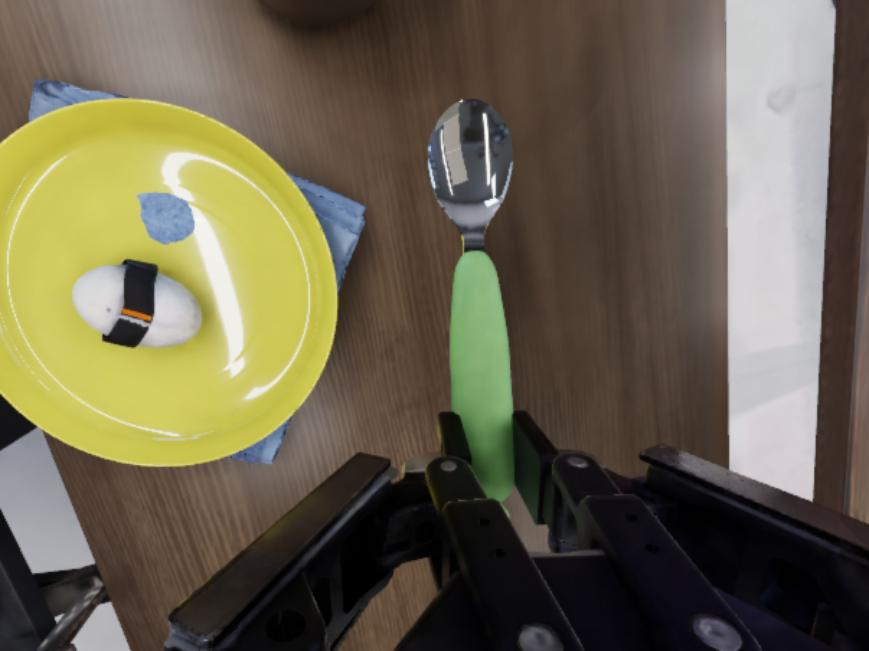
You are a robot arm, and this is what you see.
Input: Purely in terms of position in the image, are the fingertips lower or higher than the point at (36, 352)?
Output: lower
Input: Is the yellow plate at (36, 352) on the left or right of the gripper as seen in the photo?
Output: left
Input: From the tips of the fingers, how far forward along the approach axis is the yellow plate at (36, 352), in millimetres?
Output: ~99 mm
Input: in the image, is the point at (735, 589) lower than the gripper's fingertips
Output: yes
